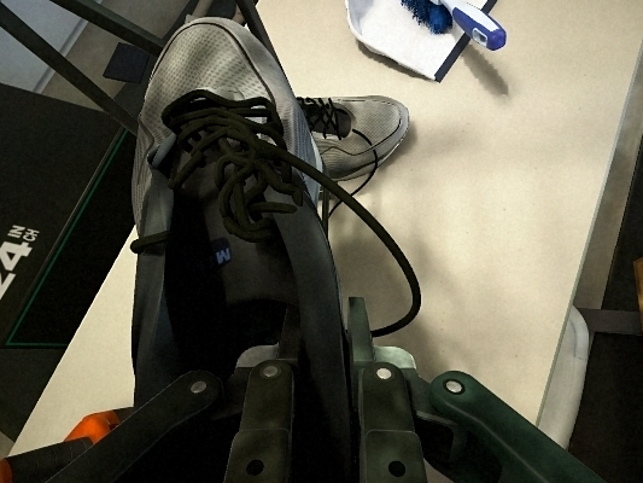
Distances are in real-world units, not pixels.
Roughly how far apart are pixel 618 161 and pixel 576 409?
3.533ft

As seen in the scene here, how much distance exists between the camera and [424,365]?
432mm

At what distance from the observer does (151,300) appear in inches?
4.72

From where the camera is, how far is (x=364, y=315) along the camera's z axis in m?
0.13

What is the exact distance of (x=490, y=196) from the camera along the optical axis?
1.550ft

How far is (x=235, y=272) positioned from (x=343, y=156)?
36.9 cm

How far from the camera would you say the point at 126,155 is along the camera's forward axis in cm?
119.0

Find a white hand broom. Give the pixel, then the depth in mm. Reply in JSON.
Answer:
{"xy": [489, 35], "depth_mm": 409}

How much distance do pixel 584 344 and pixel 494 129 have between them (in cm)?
42.0

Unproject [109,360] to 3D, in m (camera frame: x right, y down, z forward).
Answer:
(-0.302, 0.169, 0.528)

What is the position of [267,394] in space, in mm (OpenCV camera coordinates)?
(-14, 39, 95)

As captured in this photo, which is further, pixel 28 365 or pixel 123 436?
pixel 28 365

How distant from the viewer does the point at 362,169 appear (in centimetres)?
50.9

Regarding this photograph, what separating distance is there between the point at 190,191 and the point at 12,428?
1.92m

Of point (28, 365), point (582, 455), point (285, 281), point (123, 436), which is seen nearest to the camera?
point (123, 436)

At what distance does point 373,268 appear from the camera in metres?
0.48

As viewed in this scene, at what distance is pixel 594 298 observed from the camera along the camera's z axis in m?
1.17
